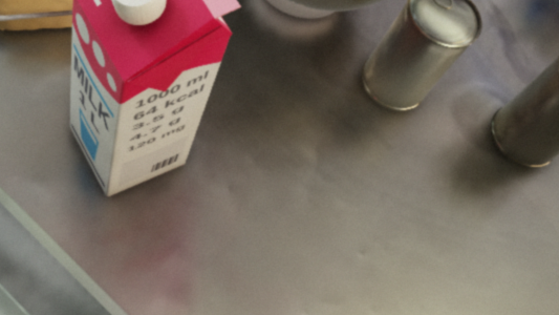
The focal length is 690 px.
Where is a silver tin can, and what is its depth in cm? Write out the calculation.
Pixel: (434, 40)
Opposite edges: (392, 23), (446, 71)
Apparent span = √((446 - 392)² + (71 - 23)²) = 72 px
Physical span ≈ 6.3 cm
Depth = focal length · physical span / apparent span = 690 · 6.3 / 72 = 60.4 cm
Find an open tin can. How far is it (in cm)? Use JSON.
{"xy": [529, 126], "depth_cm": 60.7}
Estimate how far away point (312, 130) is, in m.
0.617
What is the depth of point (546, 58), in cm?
71.3
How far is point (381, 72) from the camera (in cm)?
62.0
